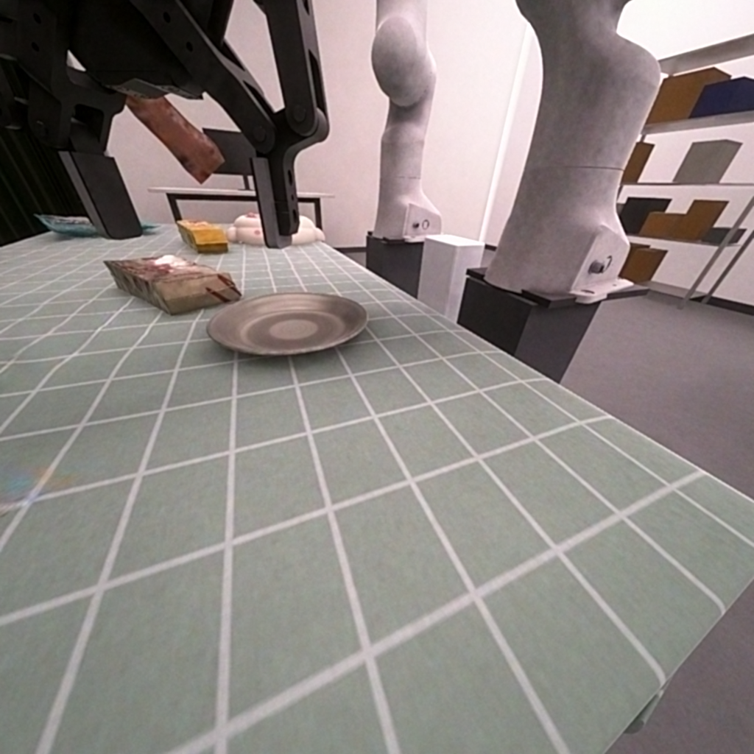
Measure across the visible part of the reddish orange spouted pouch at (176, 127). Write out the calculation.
Physical size ≈ 8.0 cm
Edges: (162, 142), (185, 118)
Size in the image = √((185 − 162)² + (142 − 118)²) = 33 px
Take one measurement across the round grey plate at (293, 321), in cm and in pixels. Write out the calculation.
Physical size ≈ 13.7 cm
Edges: (206, 327), (368, 318)
Size in the image = √((368 − 206)² + (327 − 318)²) = 162 px
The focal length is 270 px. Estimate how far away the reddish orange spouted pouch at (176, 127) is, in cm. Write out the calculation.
Distance from the camera = focal length × physical size ÷ size in the image = 270 × 8.0 ÷ 33 = 65.5 cm
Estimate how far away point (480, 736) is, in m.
0.07
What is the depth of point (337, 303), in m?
0.30
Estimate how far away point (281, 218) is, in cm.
13.6
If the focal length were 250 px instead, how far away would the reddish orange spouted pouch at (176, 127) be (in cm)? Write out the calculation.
Distance from the camera = focal length × physical size ÷ size in the image = 250 × 8.0 ÷ 33 = 60.6 cm
